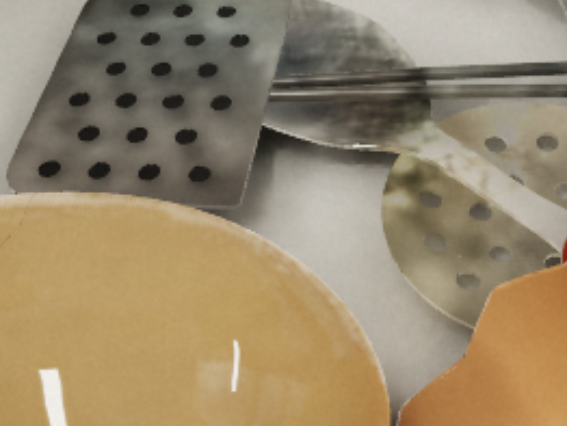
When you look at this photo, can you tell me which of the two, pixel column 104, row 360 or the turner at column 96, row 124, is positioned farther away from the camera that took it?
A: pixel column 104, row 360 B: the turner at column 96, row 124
B
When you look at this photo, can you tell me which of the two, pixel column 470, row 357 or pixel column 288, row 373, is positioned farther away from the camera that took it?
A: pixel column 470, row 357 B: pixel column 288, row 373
A
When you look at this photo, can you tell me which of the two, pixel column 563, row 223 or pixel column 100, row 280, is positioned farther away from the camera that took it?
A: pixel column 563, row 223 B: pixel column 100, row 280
A
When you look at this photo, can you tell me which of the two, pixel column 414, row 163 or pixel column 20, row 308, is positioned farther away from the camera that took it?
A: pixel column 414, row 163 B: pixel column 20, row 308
A
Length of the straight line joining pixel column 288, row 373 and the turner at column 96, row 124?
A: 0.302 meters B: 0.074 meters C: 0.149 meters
B
